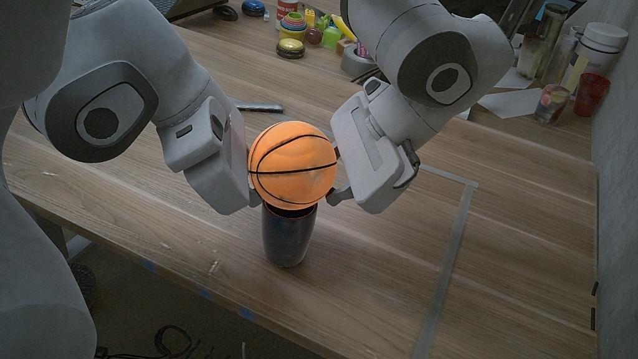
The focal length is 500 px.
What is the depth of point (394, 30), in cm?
52.7
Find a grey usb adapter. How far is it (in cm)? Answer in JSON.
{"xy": [244, 108], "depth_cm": 109.2}
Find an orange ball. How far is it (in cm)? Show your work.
Location: (308, 172)
Opposite edges: (247, 165), (337, 165)
Span in pixels = 337 - 247 = 90 px
Actual span ≈ 11.6 cm
Depth = focal length * actual span / span in pixels = 500 * 11.6 / 90 = 64.4 cm
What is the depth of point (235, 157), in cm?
61.0
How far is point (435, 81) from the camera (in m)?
0.53
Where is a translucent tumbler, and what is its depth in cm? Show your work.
Location: (534, 46)
Opposite edges: (525, 80), (537, 34)
Span in pixels = sqrt((537 - 525)^2 + (80 - 34)^2) = 48 px
Actual span ≈ 14.0 cm
Depth = focal length * actual span / span in pixels = 500 * 14.0 / 48 = 145.8 cm
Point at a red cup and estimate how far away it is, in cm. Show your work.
Location: (585, 88)
Opposite edges: (585, 117), (596, 74)
Span in pixels = sqrt((596 - 585)^2 + (117 - 74)^2) = 44 px
Actual span ≈ 12.6 cm
Depth = focal length * actual span / span in pixels = 500 * 12.6 / 44 = 143.2 cm
